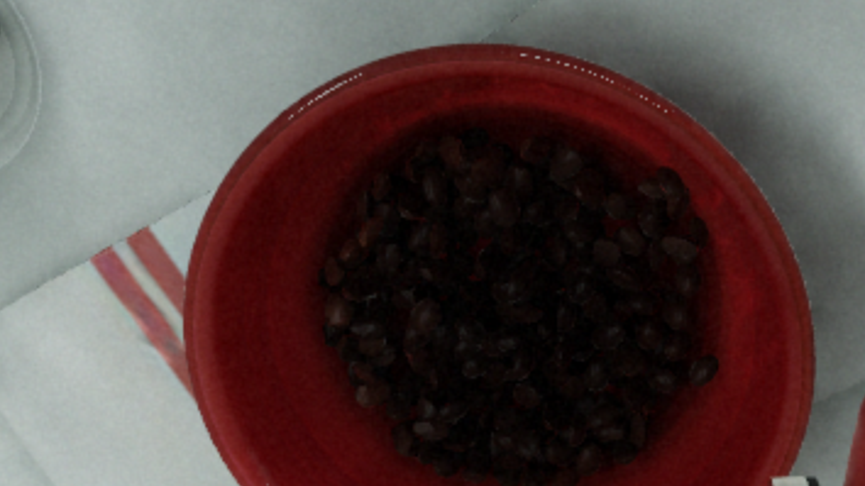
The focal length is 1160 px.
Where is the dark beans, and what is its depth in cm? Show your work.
Pixel: (533, 279)
Edges: (490, 356), (556, 262)
Size in the image = √((556 - 490)² + (356 - 262)²) = 115 px
Physical size ≈ 3.4 cm
Depth = focal length × physical size / size in the image = 1160 × 3.4 / 115 = 34.3 cm
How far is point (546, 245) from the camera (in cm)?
33.6
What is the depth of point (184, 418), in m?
0.38
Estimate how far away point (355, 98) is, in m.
0.27
